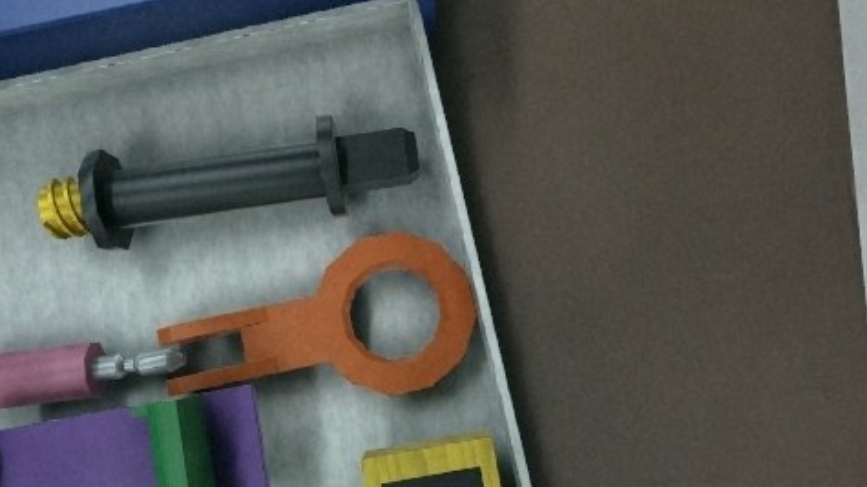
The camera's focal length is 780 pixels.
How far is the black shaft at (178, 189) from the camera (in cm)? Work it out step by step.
True span ~ 12.3 cm
Edges: (38, 211), (417, 153)
Span in pixels = sqrt((417 - 38)**2 + (211 - 153)**2) = 383 px
Distance from the camera = focal length * true span / span in pixels = 780 * 12.3 / 383 = 25.0 cm
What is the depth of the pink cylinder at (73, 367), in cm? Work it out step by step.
True span ~ 1.8 cm
Edges: (71, 344), (78, 399)
Span in pixels = sqrt((78 - 71)**2 + (399 - 344)**2) = 55 px
Distance from the camera = focal length * true span / span in pixels = 780 * 1.8 / 55 = 25.5 cm
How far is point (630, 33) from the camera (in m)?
0.285
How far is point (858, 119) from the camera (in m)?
0.283
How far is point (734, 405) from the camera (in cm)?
26.9
